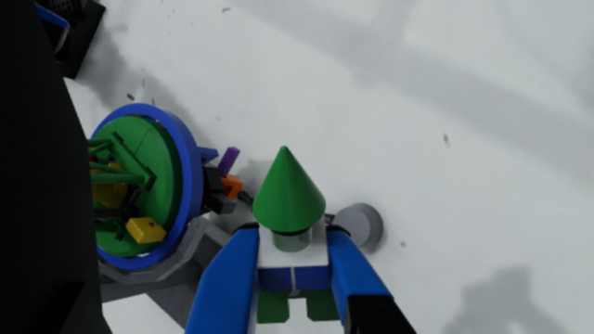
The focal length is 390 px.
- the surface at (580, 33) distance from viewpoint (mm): 237
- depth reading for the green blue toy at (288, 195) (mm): 104
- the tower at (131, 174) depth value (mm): 220
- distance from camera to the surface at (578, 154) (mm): 232
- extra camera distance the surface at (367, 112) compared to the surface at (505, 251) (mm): 53
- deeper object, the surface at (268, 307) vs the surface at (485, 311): surface at (485, 311)
